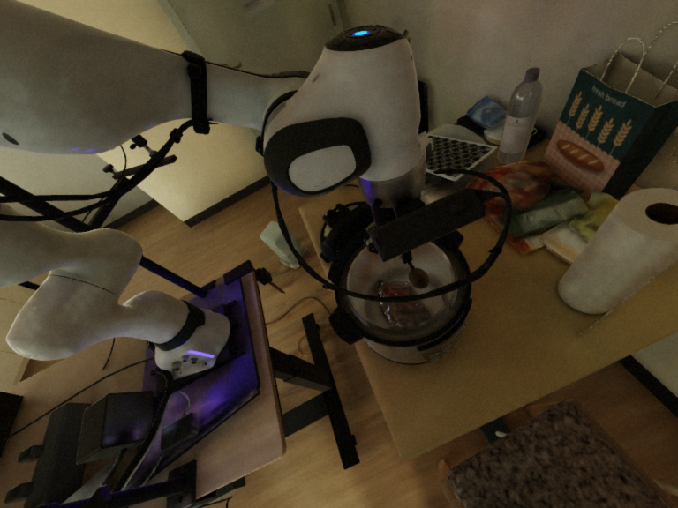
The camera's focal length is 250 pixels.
[INFO] distance the utensil at pixel 416,277 to the white paper towel roll at pixel 627,263 (inches): 13
[INFO] distance the spot at pixel 388,392 to the green packet at pixel 522,221 (inches): 23
[INFO] distance the spot at pixel 33,11 to the spot at pixel 500,368 (inches): 33
[INFO] distance the spot at pixel 640,130 to the spot at pixel 259,422 (inches): 42
[INFO] distance the spot at pixel 274,197 to the spot at pixel 350,42 (inches): 8
